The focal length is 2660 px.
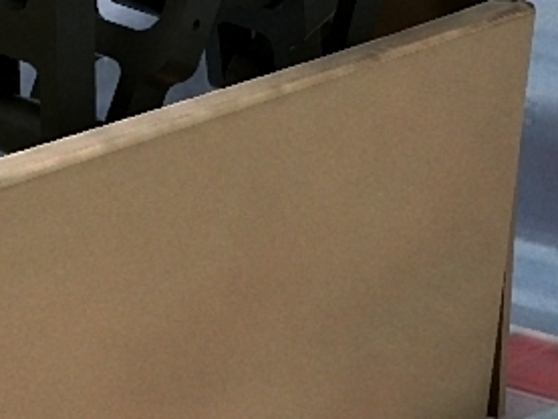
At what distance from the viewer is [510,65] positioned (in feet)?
2.02

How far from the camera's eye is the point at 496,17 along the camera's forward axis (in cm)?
60.4

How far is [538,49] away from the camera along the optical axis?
929 millimetres

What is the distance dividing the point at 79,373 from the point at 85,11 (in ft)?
0.23

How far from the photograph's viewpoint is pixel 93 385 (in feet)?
1.67

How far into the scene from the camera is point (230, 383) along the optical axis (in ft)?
1.81

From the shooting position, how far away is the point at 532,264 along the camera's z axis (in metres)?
0.92

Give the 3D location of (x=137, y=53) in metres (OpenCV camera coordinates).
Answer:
(-0.029, -0.032, 0.539)

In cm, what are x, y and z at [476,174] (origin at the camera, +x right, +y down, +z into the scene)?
(4.5, -0.8, 61.4)

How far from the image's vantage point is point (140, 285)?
51.4 centimetres

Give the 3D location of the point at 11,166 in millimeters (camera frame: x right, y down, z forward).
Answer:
(-48, -8, 478)

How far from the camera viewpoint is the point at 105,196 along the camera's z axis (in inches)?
19.57

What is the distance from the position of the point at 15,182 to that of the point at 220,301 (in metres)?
0.08

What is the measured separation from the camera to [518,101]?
62.2 cm

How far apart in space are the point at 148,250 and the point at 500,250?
14.4 centimetres
